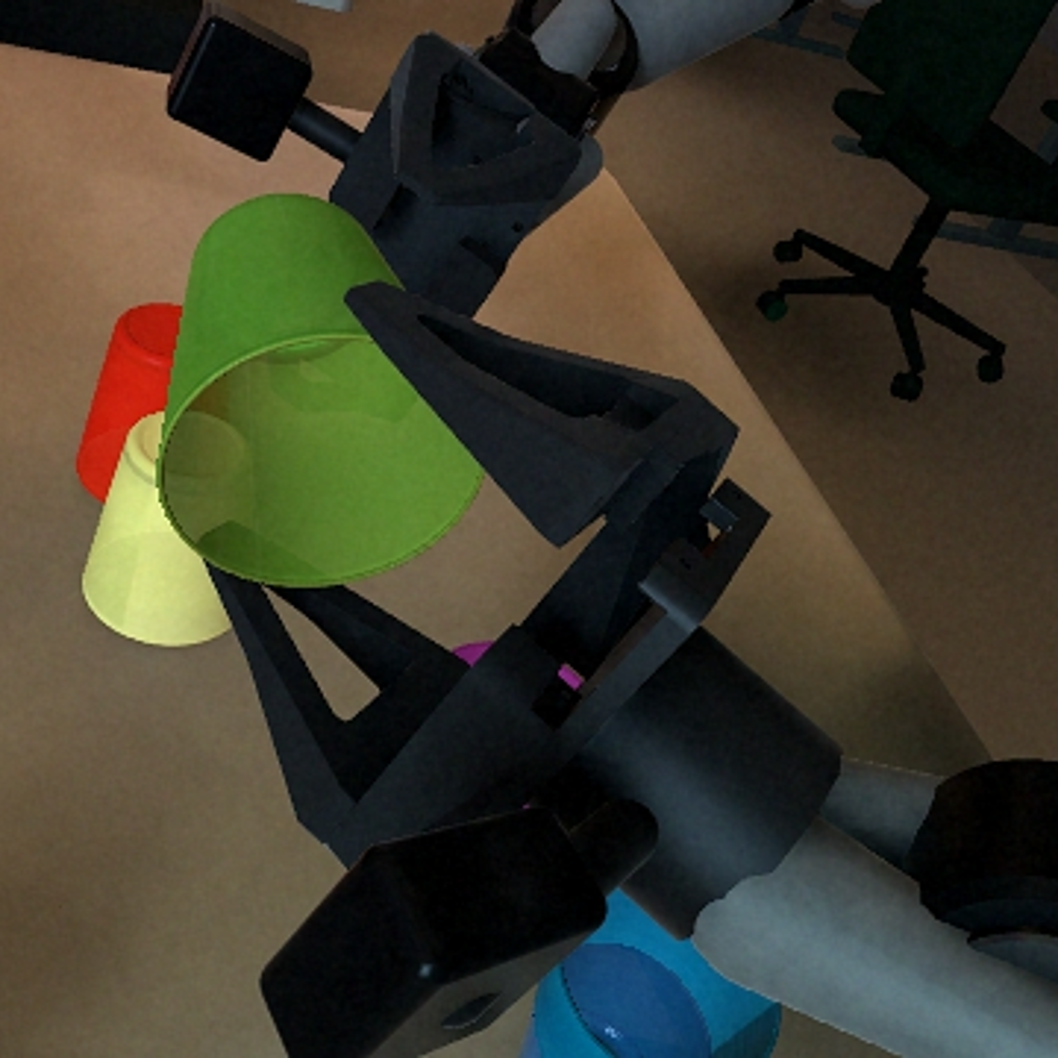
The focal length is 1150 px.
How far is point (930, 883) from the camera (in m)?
0.226
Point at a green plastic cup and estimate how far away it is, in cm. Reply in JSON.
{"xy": [263, 360], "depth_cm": 33.9}
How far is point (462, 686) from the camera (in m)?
0.235
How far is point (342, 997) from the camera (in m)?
0.171
